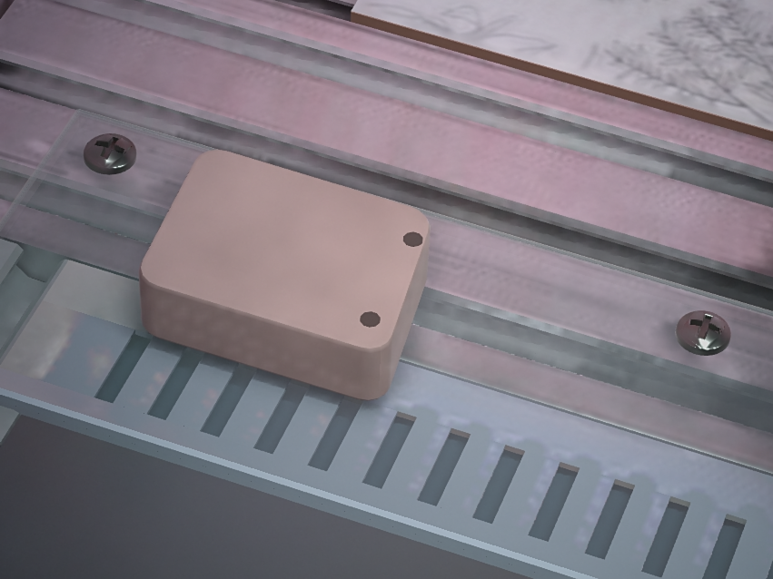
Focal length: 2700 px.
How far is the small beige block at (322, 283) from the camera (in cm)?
52.2
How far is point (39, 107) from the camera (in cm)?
57.6
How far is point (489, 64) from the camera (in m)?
0.593
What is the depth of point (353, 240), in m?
0.523
